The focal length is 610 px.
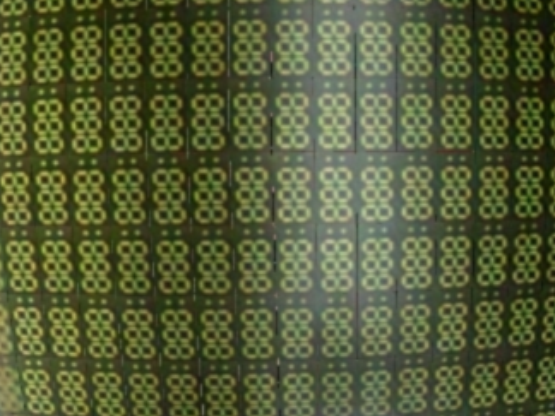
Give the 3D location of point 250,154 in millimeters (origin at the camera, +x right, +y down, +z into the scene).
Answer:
(-7, -13, 155)

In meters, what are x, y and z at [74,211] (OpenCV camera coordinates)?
(-0.053, 0.001, 0.156)

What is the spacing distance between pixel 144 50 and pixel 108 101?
16mm

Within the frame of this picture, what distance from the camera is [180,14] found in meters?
0.149

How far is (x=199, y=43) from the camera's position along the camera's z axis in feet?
0.494

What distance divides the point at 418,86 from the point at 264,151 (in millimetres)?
43

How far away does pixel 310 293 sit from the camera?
160 mm

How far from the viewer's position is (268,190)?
156 mm

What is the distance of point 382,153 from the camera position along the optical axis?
0.509ft

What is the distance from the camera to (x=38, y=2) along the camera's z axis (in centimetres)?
14.8

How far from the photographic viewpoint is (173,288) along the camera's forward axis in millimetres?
159

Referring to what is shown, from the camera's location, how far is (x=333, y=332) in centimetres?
16.1

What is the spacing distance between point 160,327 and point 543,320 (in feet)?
0.354

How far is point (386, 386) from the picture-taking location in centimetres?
16.4

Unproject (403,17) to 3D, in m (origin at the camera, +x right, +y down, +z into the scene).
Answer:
(0.032, -0.049, 0.151)

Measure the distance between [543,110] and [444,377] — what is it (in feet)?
0.261
